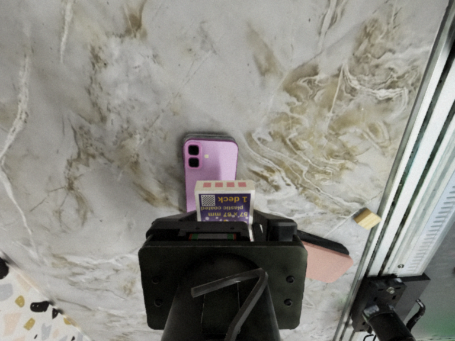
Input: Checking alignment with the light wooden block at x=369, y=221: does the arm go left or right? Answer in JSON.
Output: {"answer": "right"}
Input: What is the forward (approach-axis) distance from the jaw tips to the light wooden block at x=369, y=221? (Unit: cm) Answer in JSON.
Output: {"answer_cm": 9.3}
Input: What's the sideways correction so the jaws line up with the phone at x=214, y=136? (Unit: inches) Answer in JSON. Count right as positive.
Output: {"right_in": -0.6}
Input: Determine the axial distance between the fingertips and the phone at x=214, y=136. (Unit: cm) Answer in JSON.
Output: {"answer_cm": 5.2}
